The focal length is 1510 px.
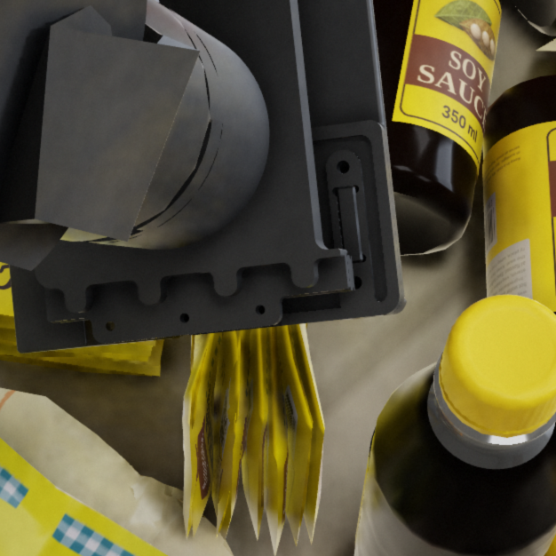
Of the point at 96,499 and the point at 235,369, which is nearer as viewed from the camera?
the point at 235,369

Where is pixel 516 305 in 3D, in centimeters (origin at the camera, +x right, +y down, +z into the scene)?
(5.7, 0.7, 36.3)

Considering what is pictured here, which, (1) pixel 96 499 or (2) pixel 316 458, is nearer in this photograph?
(2) pixel 316 458

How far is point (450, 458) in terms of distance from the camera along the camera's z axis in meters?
0.385

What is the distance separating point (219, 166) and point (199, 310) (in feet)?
0.191

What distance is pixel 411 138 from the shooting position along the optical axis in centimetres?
52.6

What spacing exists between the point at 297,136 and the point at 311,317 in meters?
0.048

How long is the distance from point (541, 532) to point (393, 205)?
0.097 meters

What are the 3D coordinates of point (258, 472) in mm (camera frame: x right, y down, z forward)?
(-6, 58, 456)

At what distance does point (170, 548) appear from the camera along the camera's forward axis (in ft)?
1.596

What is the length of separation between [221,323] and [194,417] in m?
0.062

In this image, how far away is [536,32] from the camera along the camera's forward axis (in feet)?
2.031

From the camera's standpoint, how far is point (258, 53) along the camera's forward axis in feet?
1.238

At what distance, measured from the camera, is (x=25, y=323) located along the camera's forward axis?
16.35 inches

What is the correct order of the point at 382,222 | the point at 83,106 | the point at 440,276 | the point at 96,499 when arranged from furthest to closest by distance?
the point at 440,276 → the point at 96,499 → the point at 382,222 → the point at 83,106

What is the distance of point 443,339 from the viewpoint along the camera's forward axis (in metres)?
0.553

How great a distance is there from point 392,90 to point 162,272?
0.592 feet

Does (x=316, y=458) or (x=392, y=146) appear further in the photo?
(x=392, y=146)

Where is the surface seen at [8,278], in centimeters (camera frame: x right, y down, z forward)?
(-9.2, 0.0, 51.6)

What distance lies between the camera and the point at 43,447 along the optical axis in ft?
1.583

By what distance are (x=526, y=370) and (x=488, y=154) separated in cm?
20.4

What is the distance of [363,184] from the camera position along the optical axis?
0.390m

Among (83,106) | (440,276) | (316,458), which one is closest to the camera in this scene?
(83,106)
